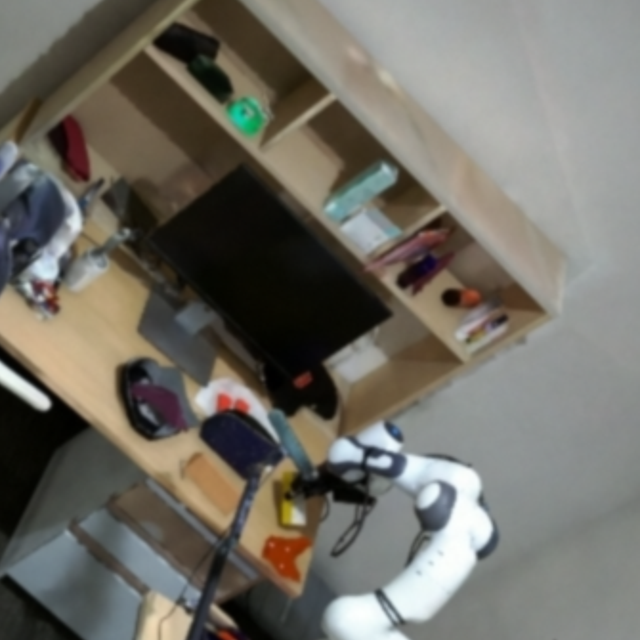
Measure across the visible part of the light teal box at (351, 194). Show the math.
Real size ≈ 20.5 cm
Opposite edges: (325, 213), (393, 166)
Size in pixels = √((393 − 325)² + (213 − 166)²) = 83 px
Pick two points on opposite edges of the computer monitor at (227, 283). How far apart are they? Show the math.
Real size ≈ 53.1 cm
Opposite edges: (166, 221), (311, 368)
Size in pixels = √((311 − 166)² + (368 − 221)²) = 206 px
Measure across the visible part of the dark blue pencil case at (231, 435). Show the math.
Real size ≈ 12.8 cm
Opposite edges: (215, 452), (252, 416)
Size in pixels = √((252 − 215)² + (452 − 416)²) = 52 px
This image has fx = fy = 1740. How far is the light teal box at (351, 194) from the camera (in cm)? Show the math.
Distance from the camera = focal length × real size / size in pixels = 1740 × 20.5 / 83 = 429.8 cm
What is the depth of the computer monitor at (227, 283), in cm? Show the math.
Distance from the camera = focal length × real size / size in pixels = 1740 × 53.1 / 206 = 448.5 cm
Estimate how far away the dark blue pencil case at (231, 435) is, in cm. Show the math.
Distance from the camera = focal length × real size / size in pixels = 1740 × 12.8 / 52 = 428.3 cm
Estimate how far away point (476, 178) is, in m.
4.291
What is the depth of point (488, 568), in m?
5.236
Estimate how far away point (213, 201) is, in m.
4.136
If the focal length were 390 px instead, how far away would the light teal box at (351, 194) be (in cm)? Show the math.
Distance from the camera = focal length × real size / size in pixels = 390 × 20.5 / 83 = 96.3 cm
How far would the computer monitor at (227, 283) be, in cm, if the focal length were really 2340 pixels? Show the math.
Distance from the camera = focal length × real size / size in pixels = 2340 × 53.1 / 206 = 603.2 cm
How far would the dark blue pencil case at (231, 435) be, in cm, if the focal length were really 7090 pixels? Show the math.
Distance from the camera = focal length × real size / size in pixels = 7090 × 12.8 / 52 = 1745.2 cm
